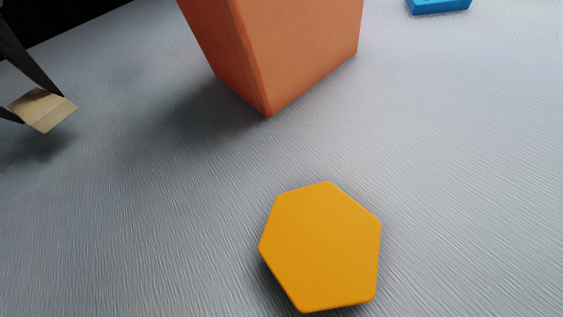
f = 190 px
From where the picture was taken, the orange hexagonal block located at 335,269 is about 7 cm away.
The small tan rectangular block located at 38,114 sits 15 cm from the camera.
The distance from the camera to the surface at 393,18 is 19 cm.
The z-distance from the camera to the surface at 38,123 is 15 cm.
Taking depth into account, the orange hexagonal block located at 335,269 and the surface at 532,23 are 24 cm apart.
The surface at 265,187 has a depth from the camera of 11 cm.
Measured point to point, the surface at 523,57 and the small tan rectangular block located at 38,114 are 36 cm apart.
